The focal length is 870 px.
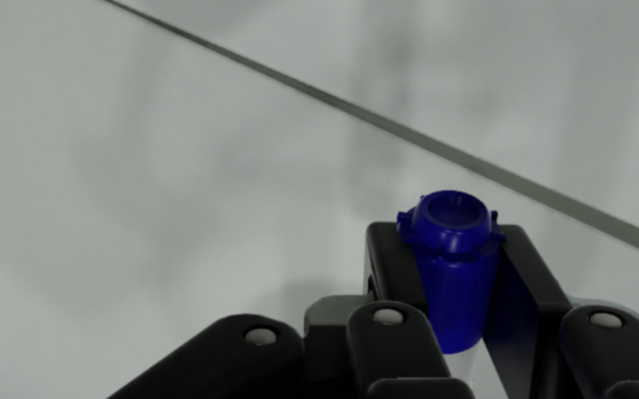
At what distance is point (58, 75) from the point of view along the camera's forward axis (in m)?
0.296

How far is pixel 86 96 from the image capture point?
0.300 metres

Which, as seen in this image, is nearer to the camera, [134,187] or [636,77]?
[636,77]

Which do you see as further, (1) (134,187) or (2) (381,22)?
(1) (134,187)

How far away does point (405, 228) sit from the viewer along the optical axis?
159 mm

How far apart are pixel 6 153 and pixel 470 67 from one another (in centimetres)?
17.3

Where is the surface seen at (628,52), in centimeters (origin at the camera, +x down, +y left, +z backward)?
(-4.3, -9.2, -25.8)

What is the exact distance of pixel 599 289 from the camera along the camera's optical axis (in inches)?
12.29

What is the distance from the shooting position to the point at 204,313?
1.159 feet

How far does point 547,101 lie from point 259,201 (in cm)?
10.7

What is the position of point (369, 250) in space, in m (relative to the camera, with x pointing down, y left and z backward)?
(0.009, -0.009, -0.156)

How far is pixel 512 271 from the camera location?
0.148m

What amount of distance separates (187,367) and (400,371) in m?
0.027

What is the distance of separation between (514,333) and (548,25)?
0.137 meters

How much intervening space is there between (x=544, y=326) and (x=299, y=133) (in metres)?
0.171

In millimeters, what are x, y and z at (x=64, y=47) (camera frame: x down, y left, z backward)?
(-51, 86, -289)

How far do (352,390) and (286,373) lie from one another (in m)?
0.011

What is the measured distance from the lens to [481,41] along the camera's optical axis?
26.3cm

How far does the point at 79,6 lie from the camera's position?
27.9cm

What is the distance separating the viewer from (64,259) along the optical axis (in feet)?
1.142
